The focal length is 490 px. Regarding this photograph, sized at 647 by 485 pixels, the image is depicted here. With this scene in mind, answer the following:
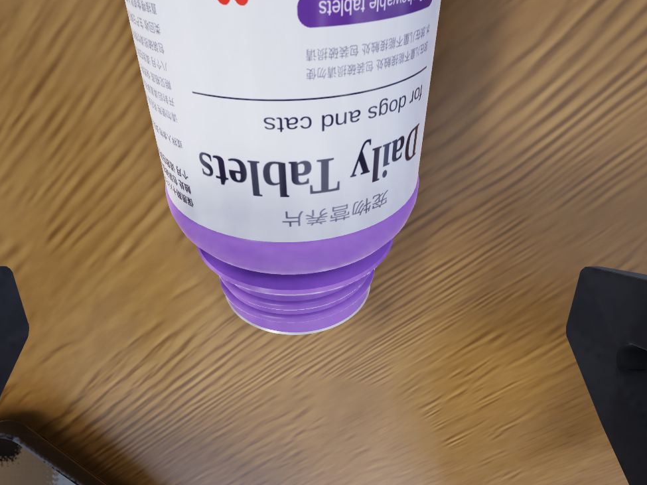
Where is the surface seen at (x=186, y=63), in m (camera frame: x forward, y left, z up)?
(0.076, 0.021, 0.028)

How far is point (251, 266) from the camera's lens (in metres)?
0.098

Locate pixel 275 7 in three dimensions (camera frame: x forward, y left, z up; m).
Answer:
(0.068, 0.007, 0.032)

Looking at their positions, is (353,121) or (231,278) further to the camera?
(231,278)

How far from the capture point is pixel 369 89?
0.079 metres

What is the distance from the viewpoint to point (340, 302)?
0.120m

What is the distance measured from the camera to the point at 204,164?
87 mm

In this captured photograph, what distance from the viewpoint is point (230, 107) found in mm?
78

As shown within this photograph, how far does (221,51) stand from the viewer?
0.073 meters

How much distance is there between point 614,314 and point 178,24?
7.9 centimetres

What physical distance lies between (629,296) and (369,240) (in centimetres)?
4.5

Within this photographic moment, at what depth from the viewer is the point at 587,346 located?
0.274 ft

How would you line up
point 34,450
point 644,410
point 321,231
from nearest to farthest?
point 644,410 < point 321,231 < point 34,450

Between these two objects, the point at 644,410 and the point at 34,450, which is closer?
the point at 644,410

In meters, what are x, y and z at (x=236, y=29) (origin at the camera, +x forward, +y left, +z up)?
(0.070, 0.012, 0.030)

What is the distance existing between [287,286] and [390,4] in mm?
59

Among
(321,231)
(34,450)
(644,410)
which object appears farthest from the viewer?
(34,450)

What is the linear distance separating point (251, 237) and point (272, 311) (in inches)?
1.19

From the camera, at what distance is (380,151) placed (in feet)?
0.288

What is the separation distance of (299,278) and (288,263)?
0.013 m

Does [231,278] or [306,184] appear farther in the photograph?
[231,278]

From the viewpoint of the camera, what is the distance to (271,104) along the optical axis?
0.076 metres
